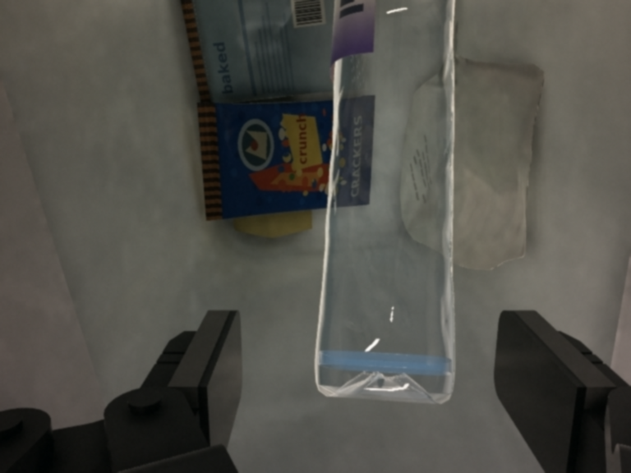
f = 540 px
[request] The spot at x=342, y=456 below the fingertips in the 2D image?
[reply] Yes
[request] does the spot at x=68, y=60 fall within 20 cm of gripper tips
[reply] Yes
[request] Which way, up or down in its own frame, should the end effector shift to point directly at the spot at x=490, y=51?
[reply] Up
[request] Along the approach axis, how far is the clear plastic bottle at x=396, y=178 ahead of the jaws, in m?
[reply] 0.108 m
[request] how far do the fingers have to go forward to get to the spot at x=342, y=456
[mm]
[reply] 72 mm
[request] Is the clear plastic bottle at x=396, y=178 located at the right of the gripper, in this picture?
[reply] Yes
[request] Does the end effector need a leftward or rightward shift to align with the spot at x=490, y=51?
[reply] Right
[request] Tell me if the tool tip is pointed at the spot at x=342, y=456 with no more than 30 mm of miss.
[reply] No
